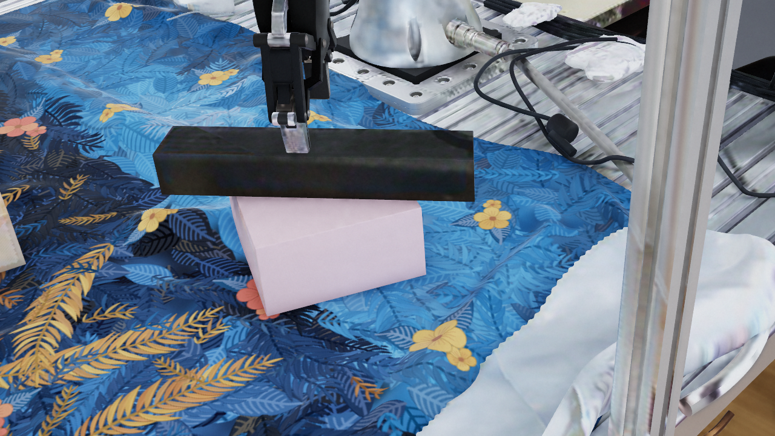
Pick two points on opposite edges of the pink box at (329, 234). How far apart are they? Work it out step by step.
True span ~ 15.7 cm
Edge pixels: (245, 257), (421, 210)
Span in the image = sqrt((421 - 245)**2 + (257 - 210)**2) = 182 px
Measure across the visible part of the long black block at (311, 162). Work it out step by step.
True span ~ 27.6 cm
Edge pixels: (153, 160), (474, 166)
Span in the image = sqrt((474 - 153)**2 + (166 - 160)**2) = 321 px
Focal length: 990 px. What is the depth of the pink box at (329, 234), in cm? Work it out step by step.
Depth = focal length * true span / span in the image = 990 * 15.7 / 182 = 85.4 cm
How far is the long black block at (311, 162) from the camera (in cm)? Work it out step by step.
Depth = focal length * true span / span in the image = 990 * 27.6 / 321 = 85.1 cm
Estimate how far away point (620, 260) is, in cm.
82.2
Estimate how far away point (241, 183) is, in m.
0.860
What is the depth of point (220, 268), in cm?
90.7
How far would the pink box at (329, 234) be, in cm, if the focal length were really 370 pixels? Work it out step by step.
Depth = focal length * true span / span in the image = 370 * 15.7 / 182 = 31.9 cm
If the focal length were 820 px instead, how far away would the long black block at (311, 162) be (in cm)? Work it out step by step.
Depth = focal length * true span / span in the image = 820 * 27.6 / 321 = 70.5 cm
